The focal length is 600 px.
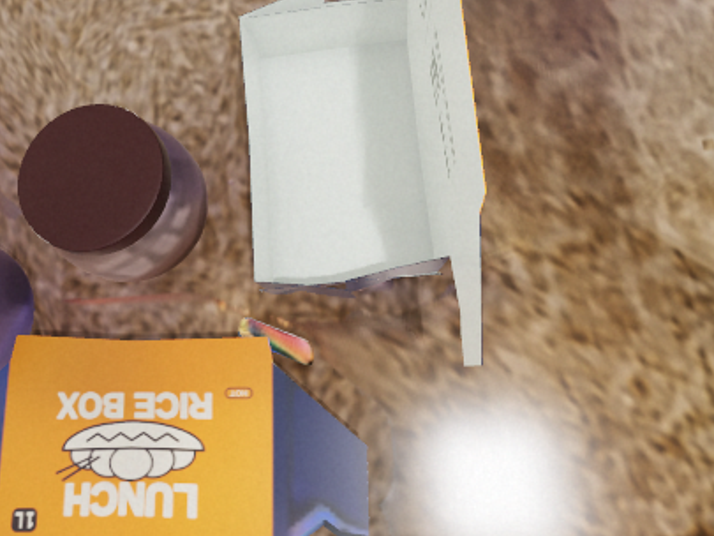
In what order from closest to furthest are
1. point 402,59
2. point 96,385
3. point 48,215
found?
point 48,215
point 96,385
point 402,59

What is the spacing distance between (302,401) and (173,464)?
8.7 cm

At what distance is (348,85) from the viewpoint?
0.425m

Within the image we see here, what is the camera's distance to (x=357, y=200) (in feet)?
1.342

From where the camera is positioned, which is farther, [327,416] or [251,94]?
[251,94]

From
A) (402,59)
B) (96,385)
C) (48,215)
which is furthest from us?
(402,59)

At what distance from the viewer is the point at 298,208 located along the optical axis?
0.411 meters

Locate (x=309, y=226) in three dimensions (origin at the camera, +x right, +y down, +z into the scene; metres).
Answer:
(-0.033, -0.029, 0.408)

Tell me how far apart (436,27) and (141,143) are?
0.586 feet

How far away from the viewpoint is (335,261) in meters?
0.402

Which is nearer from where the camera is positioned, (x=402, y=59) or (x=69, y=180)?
(x=69, y=180)

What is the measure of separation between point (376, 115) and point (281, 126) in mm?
68

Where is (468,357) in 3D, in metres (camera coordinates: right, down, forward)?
(0.053, 0.043, 0.304)

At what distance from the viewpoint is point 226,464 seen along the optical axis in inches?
14.05

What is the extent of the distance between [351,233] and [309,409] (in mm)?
119

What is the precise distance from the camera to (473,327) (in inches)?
10.96

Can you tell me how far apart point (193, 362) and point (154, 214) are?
9.7 centimetres

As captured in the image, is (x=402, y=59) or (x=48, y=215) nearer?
(x=48, y=215)

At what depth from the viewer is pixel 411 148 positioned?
41.5 cm

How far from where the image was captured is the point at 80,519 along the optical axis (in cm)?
35.3

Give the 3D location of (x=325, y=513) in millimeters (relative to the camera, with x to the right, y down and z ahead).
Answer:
(-19, 141, 351)

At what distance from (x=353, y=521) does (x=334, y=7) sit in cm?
31.3

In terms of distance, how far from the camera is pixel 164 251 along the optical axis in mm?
367
